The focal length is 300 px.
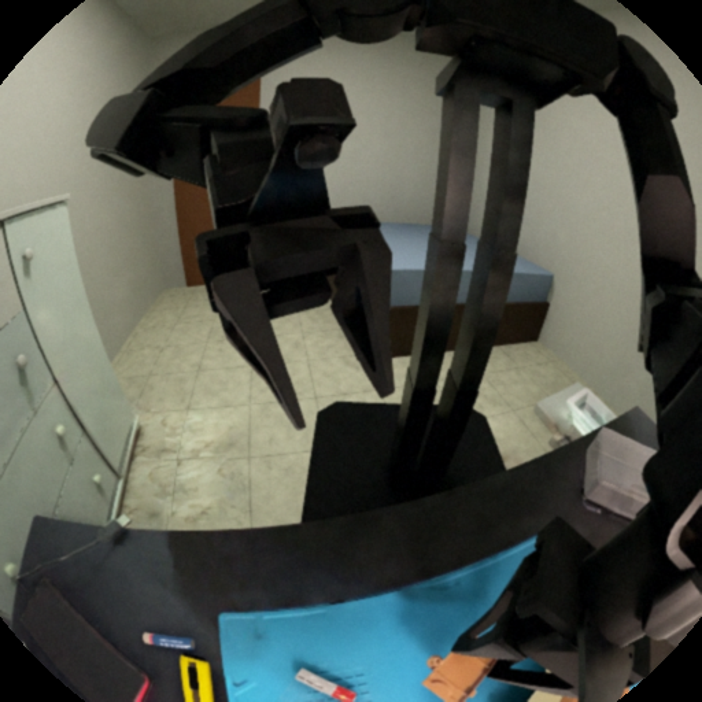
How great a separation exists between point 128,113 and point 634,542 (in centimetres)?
50.5

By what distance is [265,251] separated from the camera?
132 mm

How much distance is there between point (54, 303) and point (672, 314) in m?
1.314

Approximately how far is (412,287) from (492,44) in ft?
4.459

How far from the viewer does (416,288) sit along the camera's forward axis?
155.2 cm

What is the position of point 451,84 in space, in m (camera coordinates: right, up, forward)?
(0.144, 0.380, 0.297)

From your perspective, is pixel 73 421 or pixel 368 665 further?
pixel 73 421

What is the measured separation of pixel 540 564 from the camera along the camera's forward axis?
9.0cm

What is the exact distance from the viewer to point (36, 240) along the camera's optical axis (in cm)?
50.3

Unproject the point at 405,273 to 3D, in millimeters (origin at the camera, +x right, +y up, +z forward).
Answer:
(275, 393, 1490)

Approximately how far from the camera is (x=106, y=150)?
0.211 metres

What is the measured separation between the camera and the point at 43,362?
559mm

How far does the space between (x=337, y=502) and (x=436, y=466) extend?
274 mm

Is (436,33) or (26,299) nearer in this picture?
(436,33)

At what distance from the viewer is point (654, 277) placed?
0.722 feet

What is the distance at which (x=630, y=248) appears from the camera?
1.139 meters

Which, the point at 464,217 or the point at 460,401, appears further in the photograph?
the point at 460,401
